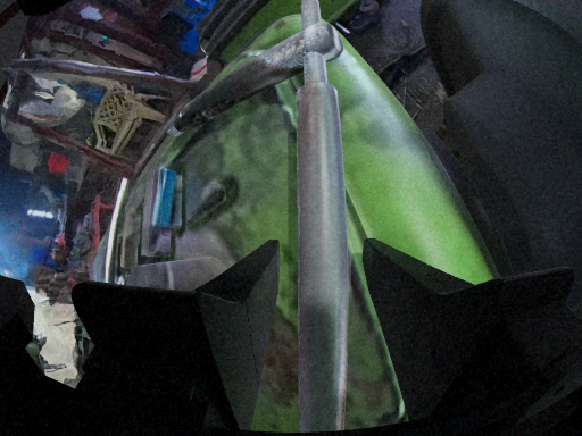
<question>Work out how far pixel column 413, row 320 is from the camera's viewpoint. Answer in a sentence.</question>
<answer>The distance from the camera to pixel column 413, row 320 comes out to 6.6 cm.</answer>
<question>Work out how far the small rectangular block at column 169, row 191 is from the camera's viewpoint. Answer in a sentence.</question>
<answer>The distance from the camera to the small rectangular block at column 169, row 191 comes out to 20.2 cm.</answer>
<question>Work out how far pixel column 506, row 21 is from the camera's viewpoint. Answer in a sentence.</question>
<answer>The distance from the camera to pixel column 506, row 21 comes out to 8.8 cm.</answer>
<question>Work out how far the long metal bar at column 331, row 270 is from the camera's viewpoint. Answer in a sentence.</question>
<answer>The distance from the camera to the long metal bar at column 331, row 270 comes out to 9.9 cm.</answer>
<question>Work out how far pixel column 273, row 56 is from the camera's viewpoint. Answer in a sentence.</question>
<answer>The distance from the camera to pixel column 273, row 56 comes out to 13.3 cm.</answer>
<question>Work out how far pixel column 196, row 203 is from the camera's viewpoint. Answer in a sentence.</question>
<answer>The distance from the camera to pixel column 196, row 203 comes out to 18.1 cm.</answer>
<question>Find which of pixel column 559, row 119 and pixel column 483, row 325 lies farther from the camera. Answer in a sentence.</question>
<answer>Given pixel column 559, row 119 and pixel column 483, row 325, the farther one from the lens is pixel column 559, row 119.</answer>
